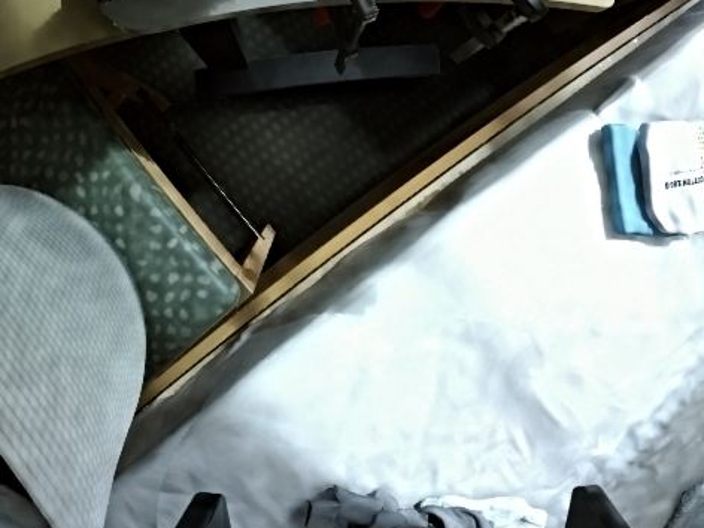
Question: Q: distance between the spot at 387,524 and the spot at 619,224?
(A) 516mm (B) 347mm
Answer: (A) 516mm

Question: Depth of the spot at 387,524 from the viewer?
(A) 556mm (B) 1094mm (C) 780mm (D) 1535mm
Answer: (A) 556mm

Question: Could you tell me how far apart the spot at 199,142 and the spot at 170,108 really are?
(A) 61mm (B) 120mm (C) 236mm (D) 465mm
Answer: (B) 120mm

Question: distance camera the spot at 243,419
(A) 1728mm (B) 990mm (C) 567mm (D) 3016mm
Answer: (C) 567mm

Question: Distance of the spot at 619,224 from the lens?
(A) 558mm (B) 318mm
Answer: (A) 558mm

Question: Between the spot at 170,108 and the spot at 24,158, which is further from where the shot was taken?
(A) the spot at 170,108 (B) the spot at 24,158
Answer: (A) the spot at 170,108

